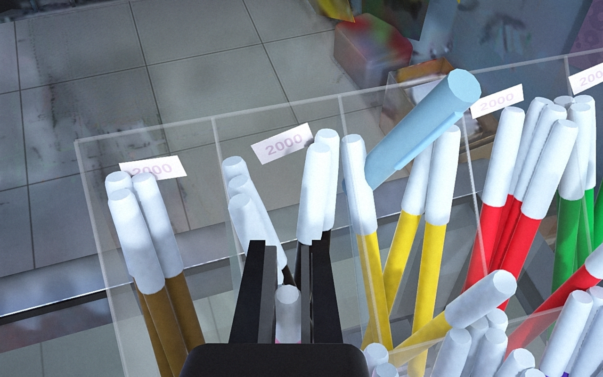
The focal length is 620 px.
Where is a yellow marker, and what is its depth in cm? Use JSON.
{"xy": [501, 284], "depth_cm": 18.1}
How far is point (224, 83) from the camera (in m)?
2.06
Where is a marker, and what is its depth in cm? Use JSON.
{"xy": [566, 323], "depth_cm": 23.2}
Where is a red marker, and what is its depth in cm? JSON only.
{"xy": [489, 196], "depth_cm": 25.2}
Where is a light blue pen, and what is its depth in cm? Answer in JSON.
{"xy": [428, 112], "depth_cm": 19.0}
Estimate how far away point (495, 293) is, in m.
0.18
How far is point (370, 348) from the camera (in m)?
0.21
